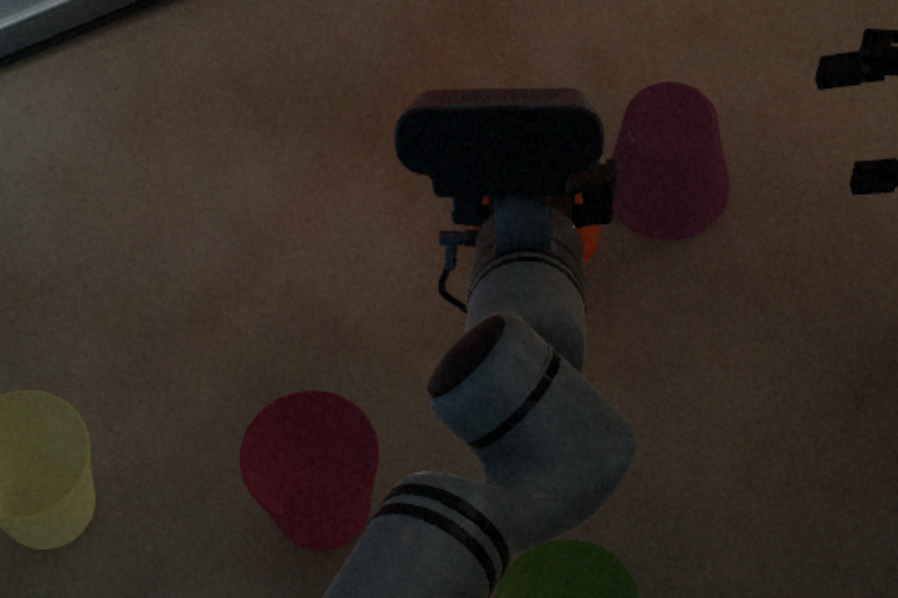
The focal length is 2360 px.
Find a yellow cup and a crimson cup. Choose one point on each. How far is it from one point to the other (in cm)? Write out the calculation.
Yellow cup: pixel (34, 458), depth ≈ 136.5 cm
Crimson cup: pixel (317, 494), depth ≈ 135.3 cm
Gap across the image ≈ 16.5 cm
Depth gap = 136.5 − 135.3 = 1.2 cm
Straight-line distance = √(gap across the image² + depth gap²) = √(16.5² + 1.2²) = 16.5 cm
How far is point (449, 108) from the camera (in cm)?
112.0
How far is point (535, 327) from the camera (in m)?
1.07
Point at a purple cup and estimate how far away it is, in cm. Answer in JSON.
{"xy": [682, 158], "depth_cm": 135.7}
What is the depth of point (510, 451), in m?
1.01
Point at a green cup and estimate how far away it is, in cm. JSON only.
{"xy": [565, 597], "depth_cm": 130.2}
